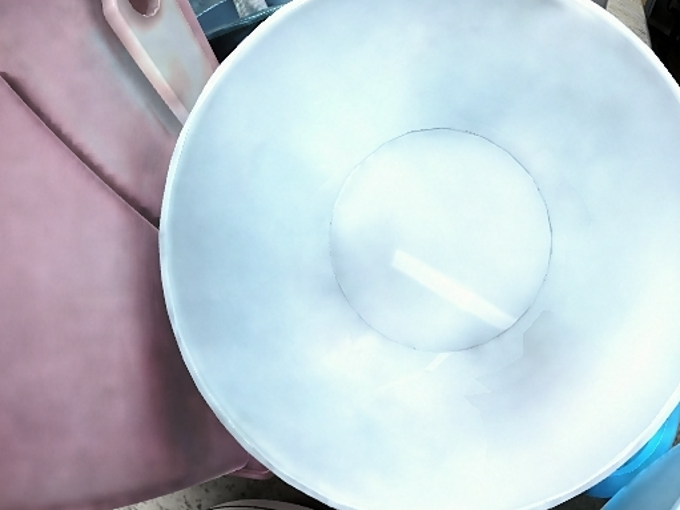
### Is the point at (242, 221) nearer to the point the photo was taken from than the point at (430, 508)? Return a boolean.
False

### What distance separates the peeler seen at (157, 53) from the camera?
8.0 cm

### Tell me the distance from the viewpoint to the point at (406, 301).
11.3 cm

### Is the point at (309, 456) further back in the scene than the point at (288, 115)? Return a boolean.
False

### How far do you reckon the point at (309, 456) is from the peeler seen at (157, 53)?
13.3 cm

